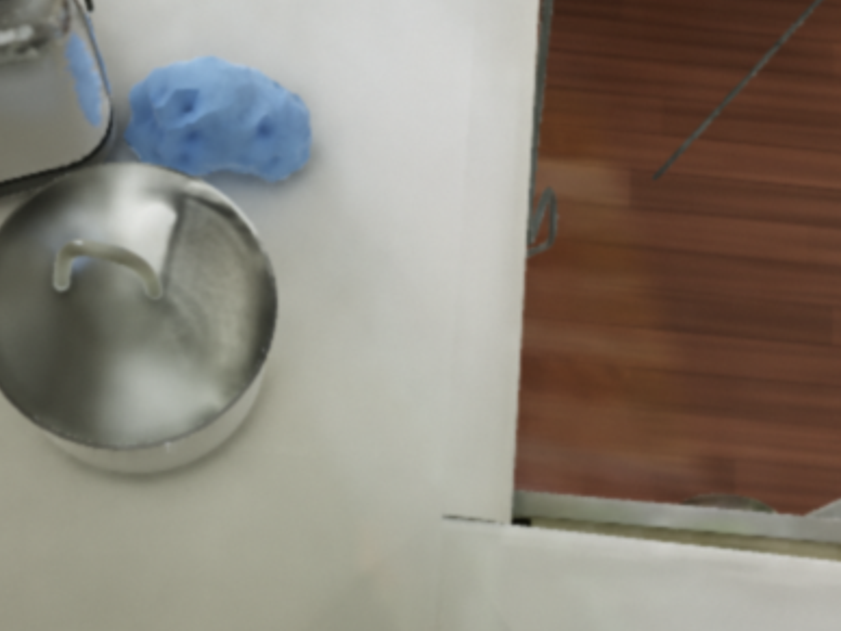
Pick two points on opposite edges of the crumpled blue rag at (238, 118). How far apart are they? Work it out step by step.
Actual size: about 11.9 cm
Edge pixels: (130, 109), (309, 124)
Apparent size = sqrt((309 - 130)^2 + (124 - 109)^2) = 180 px
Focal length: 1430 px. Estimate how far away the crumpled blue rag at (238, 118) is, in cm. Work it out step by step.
Depth = focal length * actual size / apparent size = 1430 * 11.9 / 180 = 94.5 cm
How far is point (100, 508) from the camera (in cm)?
91.5
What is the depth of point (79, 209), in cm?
83.1
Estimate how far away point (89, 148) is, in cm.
93.9
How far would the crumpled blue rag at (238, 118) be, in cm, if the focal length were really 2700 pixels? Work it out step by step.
Depth = focal length * actual size / apparent size = 2700 * 11.9 / 180 = 178.5 cm
